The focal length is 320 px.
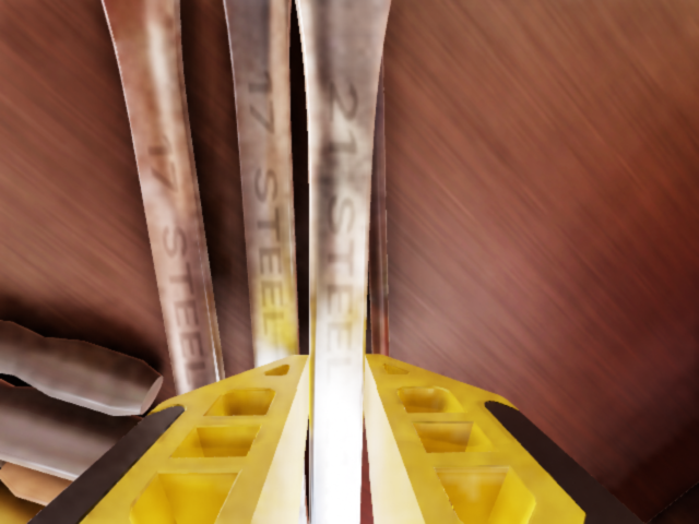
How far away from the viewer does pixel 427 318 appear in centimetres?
10.5

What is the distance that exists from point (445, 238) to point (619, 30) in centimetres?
7.4

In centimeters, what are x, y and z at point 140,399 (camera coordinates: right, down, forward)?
(-5.9, 3.9, 9.1)

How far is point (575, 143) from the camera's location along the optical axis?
3.78 inches

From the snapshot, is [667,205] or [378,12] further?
[667,205]

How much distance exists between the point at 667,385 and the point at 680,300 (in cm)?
3.2

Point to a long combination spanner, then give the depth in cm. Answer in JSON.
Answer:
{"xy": [164, 91], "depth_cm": 7.9}

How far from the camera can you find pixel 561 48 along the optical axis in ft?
0.297

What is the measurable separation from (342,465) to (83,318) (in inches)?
3.52

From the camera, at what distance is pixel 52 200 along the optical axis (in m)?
0.092

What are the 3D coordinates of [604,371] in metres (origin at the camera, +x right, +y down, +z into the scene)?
(0.089, 0.038, 0.113)

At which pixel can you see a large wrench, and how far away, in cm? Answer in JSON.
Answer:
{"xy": [338, 284], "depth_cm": 8.0}

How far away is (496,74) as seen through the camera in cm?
9.1

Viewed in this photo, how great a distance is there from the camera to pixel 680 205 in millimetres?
102

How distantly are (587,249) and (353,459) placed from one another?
0.096 metres

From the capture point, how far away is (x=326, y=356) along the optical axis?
0.083 metres

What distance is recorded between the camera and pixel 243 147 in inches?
3.36

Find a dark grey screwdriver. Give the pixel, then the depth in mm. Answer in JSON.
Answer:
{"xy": [117, 394], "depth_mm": 89}

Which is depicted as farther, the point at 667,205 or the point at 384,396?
the point at 667,205
